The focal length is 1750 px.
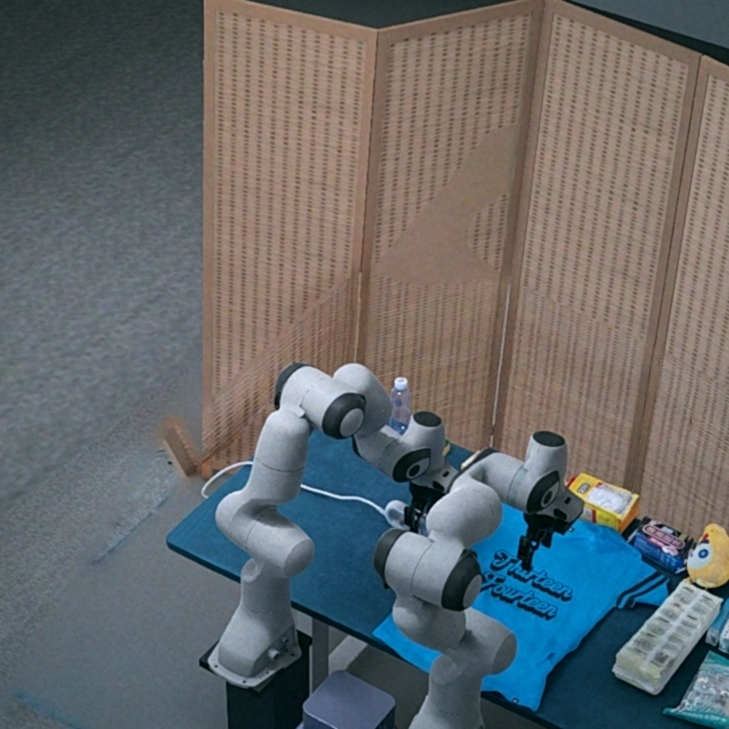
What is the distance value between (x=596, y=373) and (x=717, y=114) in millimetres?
1010

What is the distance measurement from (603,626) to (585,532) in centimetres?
29.6

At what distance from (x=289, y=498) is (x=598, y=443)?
5.948 ft

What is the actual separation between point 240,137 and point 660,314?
1.270 meters

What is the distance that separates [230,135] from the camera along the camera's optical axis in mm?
4864

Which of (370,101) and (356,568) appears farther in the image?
(370,101)

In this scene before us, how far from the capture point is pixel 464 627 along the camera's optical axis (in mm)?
3465

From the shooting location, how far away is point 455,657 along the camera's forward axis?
3.565 meters

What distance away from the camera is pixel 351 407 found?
366.1 cm

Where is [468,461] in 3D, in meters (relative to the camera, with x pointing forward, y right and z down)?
(4.513, 0.267, 0.250)

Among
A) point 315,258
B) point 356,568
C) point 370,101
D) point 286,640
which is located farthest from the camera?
point 315,258

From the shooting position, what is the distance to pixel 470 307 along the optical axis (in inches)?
205.86

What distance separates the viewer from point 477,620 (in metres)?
3.555

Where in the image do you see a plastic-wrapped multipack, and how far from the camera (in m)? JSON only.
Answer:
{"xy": [690, 609], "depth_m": 4.044}

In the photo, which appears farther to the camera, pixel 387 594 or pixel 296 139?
pixel 296 139

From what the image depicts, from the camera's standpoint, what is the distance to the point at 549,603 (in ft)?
13.605

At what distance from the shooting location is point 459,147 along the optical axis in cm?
484.7

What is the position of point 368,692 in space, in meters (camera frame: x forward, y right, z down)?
(3.901, 0.009, 0.729)
